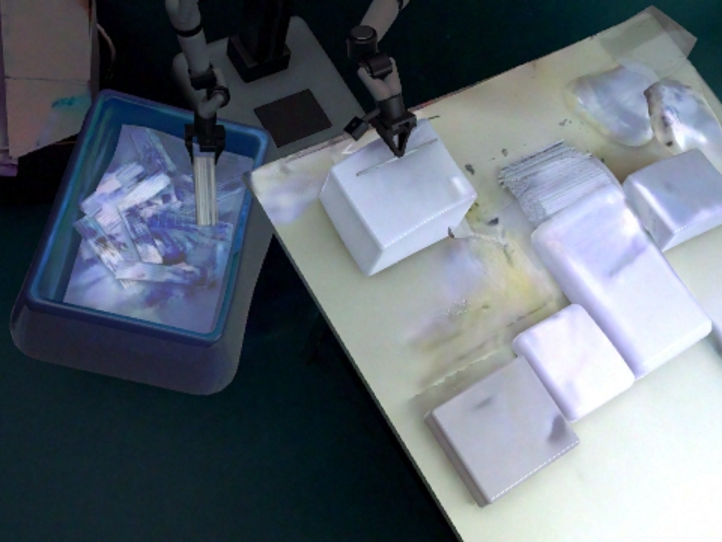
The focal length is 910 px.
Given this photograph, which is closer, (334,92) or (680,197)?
(680,197)

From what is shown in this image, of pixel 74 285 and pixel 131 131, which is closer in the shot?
pixel 74 285

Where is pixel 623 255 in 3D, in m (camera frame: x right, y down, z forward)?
(0.613, -0.037, 2.106)

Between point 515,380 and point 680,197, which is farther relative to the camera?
point 680,197

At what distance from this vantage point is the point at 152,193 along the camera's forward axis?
7.860 feet

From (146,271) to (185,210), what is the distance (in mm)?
207

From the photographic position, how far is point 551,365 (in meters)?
1.974

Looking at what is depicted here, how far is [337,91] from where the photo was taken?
2.904m

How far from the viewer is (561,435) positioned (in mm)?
1916

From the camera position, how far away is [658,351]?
2016mm

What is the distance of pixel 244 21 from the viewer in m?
2.712

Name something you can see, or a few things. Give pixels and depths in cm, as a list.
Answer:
- clear plastic bag (208,210): 233.4 cm
- large bin (128,354): 225.7 cm
- white rectangular block (397,223): 193.3 cm

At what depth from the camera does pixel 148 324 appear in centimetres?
218.9

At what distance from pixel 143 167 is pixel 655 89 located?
138.3 cm

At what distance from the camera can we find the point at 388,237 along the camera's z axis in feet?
6.286

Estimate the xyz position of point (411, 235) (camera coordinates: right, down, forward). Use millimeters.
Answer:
(108, -76, 1951)

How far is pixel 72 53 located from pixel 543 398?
161.7 cm

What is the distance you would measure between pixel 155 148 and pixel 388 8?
83.9 centimetres
